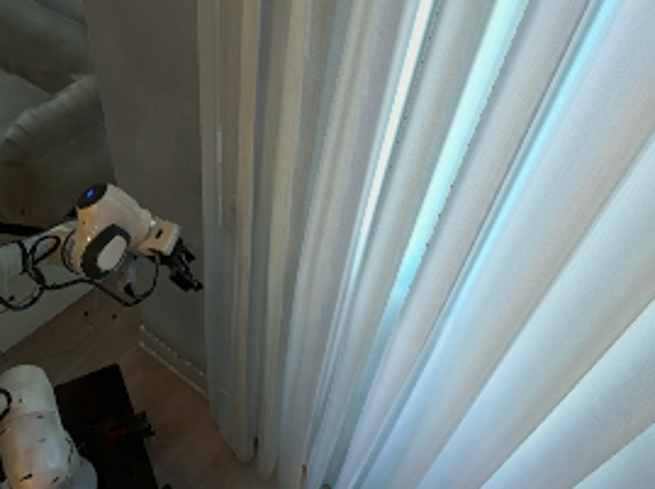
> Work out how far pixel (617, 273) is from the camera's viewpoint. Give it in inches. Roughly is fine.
About 31 inches from the camera.
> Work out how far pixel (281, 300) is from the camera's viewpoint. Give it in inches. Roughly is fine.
About 49 inches from the camera.
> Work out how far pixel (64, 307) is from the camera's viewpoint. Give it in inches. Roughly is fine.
About 99 inches from the camera.
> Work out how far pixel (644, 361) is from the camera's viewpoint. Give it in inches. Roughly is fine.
About 34 inches from the camera.
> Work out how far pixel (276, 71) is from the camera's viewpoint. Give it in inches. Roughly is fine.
About 40 inches from the camera.
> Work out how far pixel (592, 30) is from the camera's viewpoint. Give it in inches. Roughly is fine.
About 30 inches from the camera.
